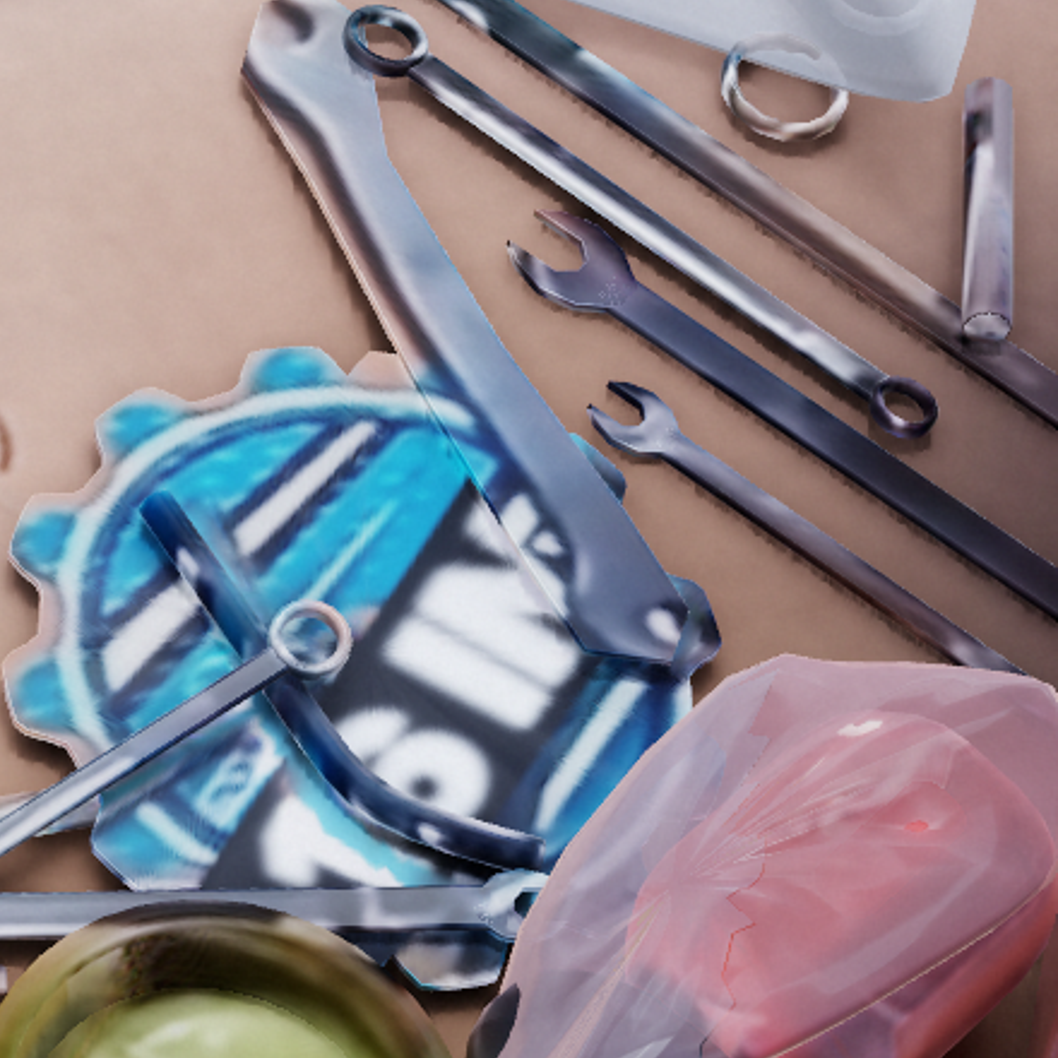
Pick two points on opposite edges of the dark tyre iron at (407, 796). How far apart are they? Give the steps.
Real size ≈ 8.2 cm
Endpoints: (274, 710), (516, 868)
Size in the image = √((516 − 274)² + (868 − 710)²) = 289 px
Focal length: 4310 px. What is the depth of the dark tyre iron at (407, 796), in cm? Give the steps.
Depth = focal length × real size ÷ size in the image = 4310 × 8.2 ÷ 289 = 122.3 cm
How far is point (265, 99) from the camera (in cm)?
134.5
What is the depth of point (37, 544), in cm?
124.5
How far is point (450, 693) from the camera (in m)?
1.246
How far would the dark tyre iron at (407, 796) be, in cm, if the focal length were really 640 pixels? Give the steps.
Depth = focal length × real size ÷ size in the image = 640 × 8.2 ÷ 289 = 18.2 cm
